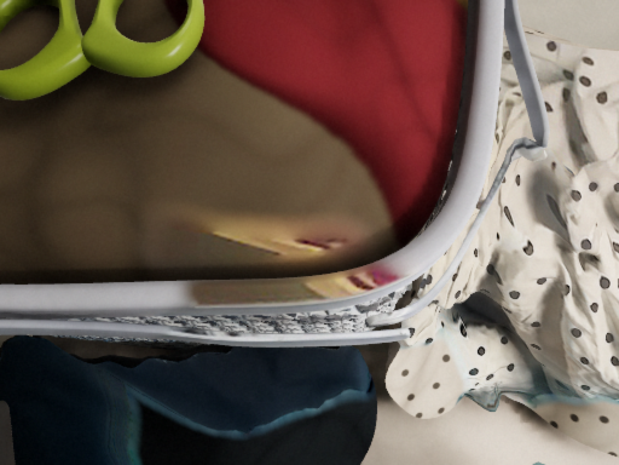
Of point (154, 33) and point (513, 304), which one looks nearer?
point (154, 33)

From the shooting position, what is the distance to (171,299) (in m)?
0.168

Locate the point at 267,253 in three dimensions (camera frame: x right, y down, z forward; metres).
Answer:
(-0.014, 0.007, 0.176)

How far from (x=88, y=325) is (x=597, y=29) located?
480 millimetres

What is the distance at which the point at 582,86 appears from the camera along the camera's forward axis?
0.276 meters

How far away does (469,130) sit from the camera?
184mm

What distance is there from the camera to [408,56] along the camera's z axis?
7.29 inches

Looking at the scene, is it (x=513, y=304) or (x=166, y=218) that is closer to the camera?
(x=166, y=218)

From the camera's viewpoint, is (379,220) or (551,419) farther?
(551,419)

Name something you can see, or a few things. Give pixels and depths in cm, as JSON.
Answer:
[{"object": "light grey basket", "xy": [348, 302], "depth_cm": 17.1}, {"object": "green handled scissors", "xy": [91, 50], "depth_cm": 15.7}]

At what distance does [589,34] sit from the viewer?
0.458 m

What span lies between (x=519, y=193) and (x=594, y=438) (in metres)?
0.152

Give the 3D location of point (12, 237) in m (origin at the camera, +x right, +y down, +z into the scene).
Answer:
(-0.099, 0.002, 0.176)

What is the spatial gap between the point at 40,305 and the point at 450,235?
13.5 cm

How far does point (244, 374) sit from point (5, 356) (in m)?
0.192

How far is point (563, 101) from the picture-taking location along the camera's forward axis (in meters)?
0.280

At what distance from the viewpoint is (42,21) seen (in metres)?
0.176

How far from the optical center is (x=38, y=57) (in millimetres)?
157
